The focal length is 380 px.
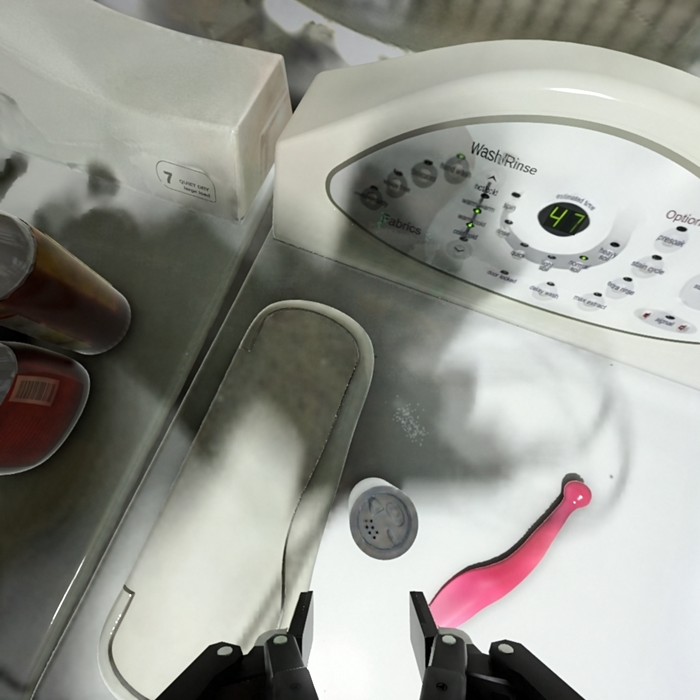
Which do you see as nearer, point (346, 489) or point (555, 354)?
point (346, 489)

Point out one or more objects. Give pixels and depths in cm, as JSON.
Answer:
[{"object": "salt shaker", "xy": [378, 519], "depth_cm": 22.5}, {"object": "bottle", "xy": [33, 268], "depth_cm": 23.8}, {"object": "detergent dispenser lid", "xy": [236, 564], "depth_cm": 28.1}, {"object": "pink plastic utensil", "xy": [469, 593], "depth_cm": 28.5}]

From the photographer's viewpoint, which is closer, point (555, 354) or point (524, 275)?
point (524, 275)

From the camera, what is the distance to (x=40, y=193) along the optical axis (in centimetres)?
38.9

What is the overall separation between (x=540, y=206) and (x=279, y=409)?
252 mm

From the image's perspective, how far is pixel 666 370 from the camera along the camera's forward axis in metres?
0.329

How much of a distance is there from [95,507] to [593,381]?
43.8 centimetres

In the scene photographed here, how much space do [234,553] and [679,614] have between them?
1.126ft

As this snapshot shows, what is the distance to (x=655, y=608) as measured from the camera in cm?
29.0

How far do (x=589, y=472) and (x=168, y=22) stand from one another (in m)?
0.845

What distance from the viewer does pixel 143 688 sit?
0.860 ft

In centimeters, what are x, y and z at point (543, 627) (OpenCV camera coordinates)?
(14.7, 21.0, 28.5)

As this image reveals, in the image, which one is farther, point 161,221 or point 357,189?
point 161,221

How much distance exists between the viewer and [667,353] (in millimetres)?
318

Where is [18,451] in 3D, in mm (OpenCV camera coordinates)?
(-243, 74, 276)

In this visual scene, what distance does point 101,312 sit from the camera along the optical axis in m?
0.305

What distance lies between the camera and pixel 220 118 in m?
0.317

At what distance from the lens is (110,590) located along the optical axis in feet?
0.944
